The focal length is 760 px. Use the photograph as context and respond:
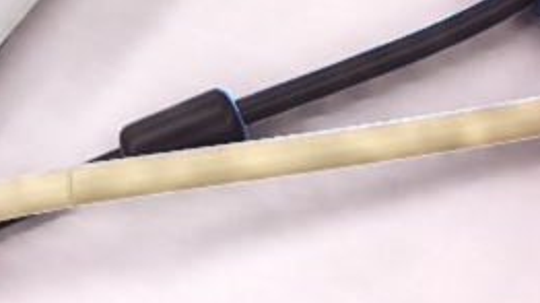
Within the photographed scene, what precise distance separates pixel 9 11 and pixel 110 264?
0.076m

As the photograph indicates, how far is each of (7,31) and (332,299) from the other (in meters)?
0.106

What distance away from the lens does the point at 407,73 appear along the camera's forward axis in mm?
157

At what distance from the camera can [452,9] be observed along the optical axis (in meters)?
0.165

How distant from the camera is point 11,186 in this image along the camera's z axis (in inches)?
4.76

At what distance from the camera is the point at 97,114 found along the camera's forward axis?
0.164 metres

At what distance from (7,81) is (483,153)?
4.21 inches

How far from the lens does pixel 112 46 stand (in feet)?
0.577

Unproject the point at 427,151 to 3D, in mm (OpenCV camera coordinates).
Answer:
(26, 0, 129)

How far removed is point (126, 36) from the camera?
0.177 meters

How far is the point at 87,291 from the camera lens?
0.139 meters

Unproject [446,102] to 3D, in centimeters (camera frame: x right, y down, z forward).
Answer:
(3.4, -1.0, 15.2)

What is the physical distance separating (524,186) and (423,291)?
0.089ft

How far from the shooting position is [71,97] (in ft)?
0.552

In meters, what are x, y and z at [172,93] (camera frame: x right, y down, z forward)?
(-0.021, -0.013, 0.164)

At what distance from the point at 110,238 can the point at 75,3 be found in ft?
0.233

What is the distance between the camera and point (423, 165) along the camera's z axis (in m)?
0.144
